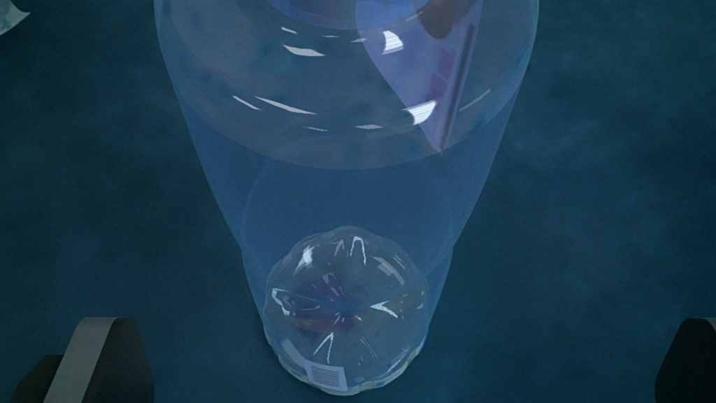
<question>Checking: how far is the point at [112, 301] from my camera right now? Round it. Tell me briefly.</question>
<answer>The point at [112, 301] is at a depth of 23 cm.</answer>
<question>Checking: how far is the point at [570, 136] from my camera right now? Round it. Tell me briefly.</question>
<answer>The point at [570, 136] is at a depth of 26 cm.</answer>
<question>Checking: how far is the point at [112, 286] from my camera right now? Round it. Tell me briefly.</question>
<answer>The point at [112, 286] is at a depth of 23 cm.</answer>
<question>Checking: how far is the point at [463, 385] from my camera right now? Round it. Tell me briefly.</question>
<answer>The point at [463, 385] is at a depth of 21 cm.</answer>
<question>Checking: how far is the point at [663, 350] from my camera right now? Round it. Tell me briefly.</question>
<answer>The point at [663, 350] is at a depth of 22 cm.</answer>
